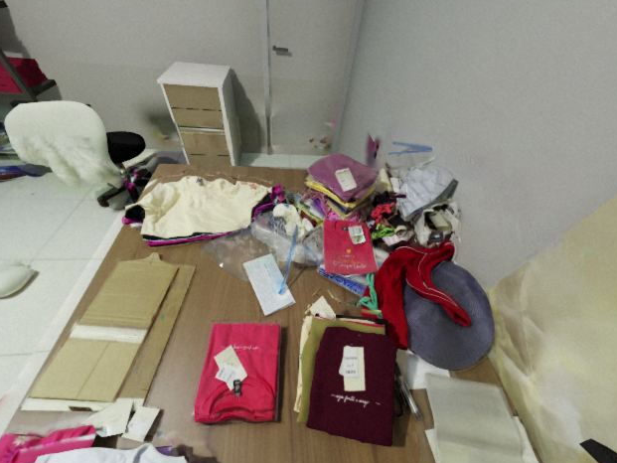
<question>What is the Euclidean distance between the bagged pink shirt at pixel (232, 384) and the surface at (341, 273)?</question>
<answer>17.4 inches</answer>
<question>So which is further, the red garment at pixel (387, 295) or the folded pinkish-red shirt at pixel (345, 251)?</question>
<answer>the folded pinkish-red shirt</answer>
<question>Which one is more distant from the lens: the surface at (462, 294) or the bagged pink shirt at pixel (232, 384)?</question>
<answer>the surface at (462, 294)</answer>
